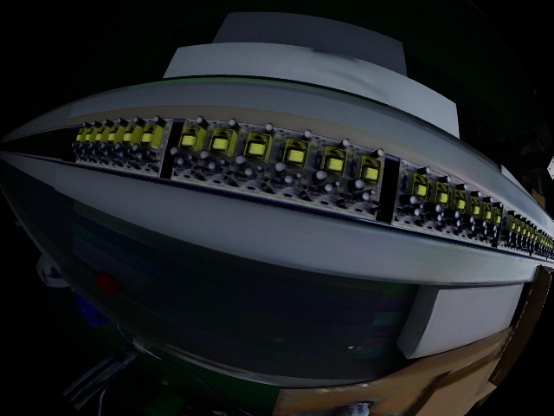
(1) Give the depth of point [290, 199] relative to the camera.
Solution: From the lens, point [290, 199] is about 18.0 cm away.
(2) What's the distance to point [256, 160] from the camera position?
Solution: From where the picture was taken, point [256, 160] is about 16.9 cm away.
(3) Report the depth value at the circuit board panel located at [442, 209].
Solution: The depth of the circuit board panel located at [442, 209] is 17.0 cm.
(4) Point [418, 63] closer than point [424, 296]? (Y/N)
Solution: N.
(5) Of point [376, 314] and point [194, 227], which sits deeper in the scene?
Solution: From the camera's viewpoint, the farther of point [376, 314] and point [194, 227] is point [376, 314].
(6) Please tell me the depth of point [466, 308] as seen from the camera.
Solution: Point [466, 308] is at a depth of 17.9 cm.
